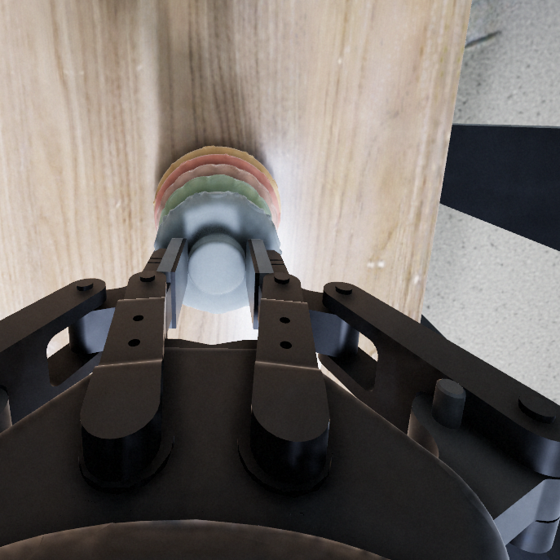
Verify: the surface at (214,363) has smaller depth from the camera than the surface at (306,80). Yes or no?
Yes
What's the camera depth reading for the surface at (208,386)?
7.4 cm
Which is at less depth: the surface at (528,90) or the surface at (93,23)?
The surface at (93,23)
